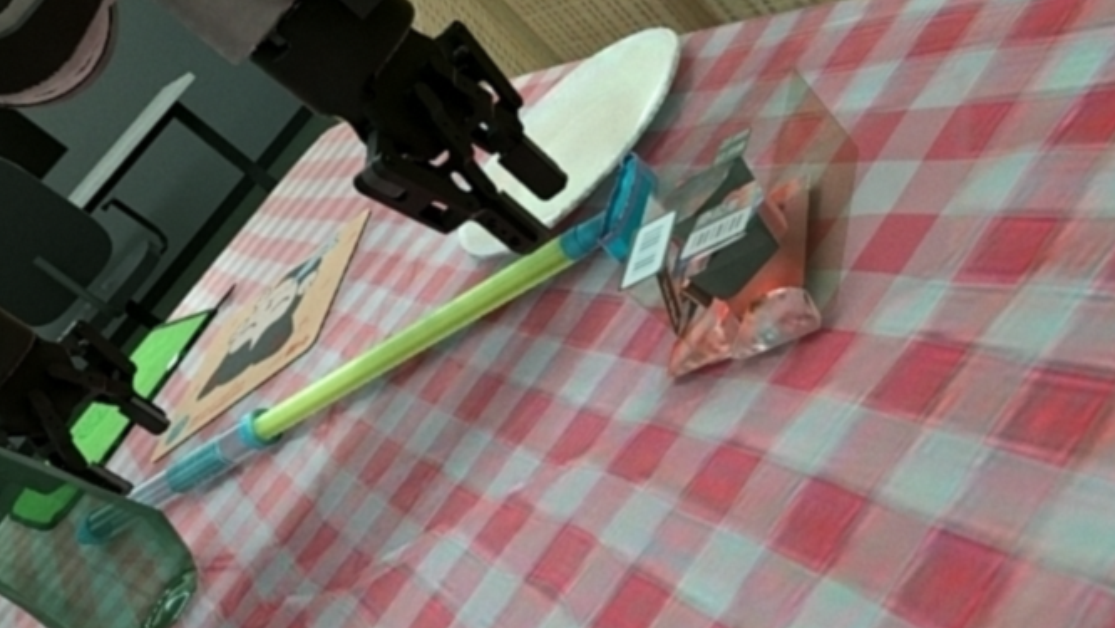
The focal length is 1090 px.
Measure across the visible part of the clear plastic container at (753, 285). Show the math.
True span ≈ 12.8 cm
Opposite edges: (693, 369), (855, 144)
Apparent span = √((855 - 693)² + (369 - 144)²) = 277 px
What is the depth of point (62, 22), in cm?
46.1
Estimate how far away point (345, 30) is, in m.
0.52
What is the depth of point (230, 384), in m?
1.01
